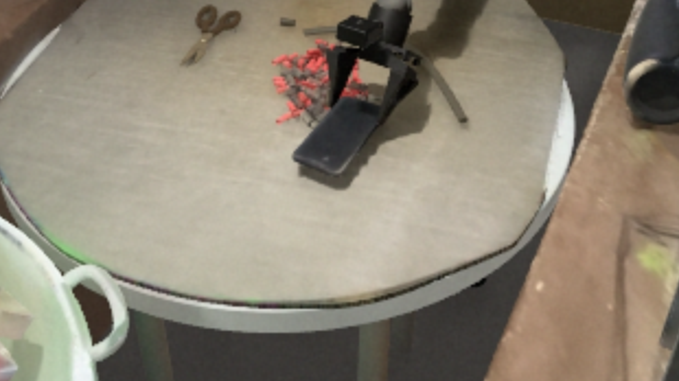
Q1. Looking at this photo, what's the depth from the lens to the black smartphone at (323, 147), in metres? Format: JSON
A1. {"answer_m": 1.31}

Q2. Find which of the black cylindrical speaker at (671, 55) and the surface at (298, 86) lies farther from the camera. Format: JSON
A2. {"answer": "surface at (298, 86)"}

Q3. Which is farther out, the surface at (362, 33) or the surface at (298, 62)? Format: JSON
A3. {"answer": "surface at (298, 62)"}

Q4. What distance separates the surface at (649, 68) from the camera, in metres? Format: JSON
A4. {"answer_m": 1.12}

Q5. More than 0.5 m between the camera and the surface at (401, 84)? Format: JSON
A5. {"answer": true}

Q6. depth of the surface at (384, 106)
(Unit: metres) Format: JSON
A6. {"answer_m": 1.32}

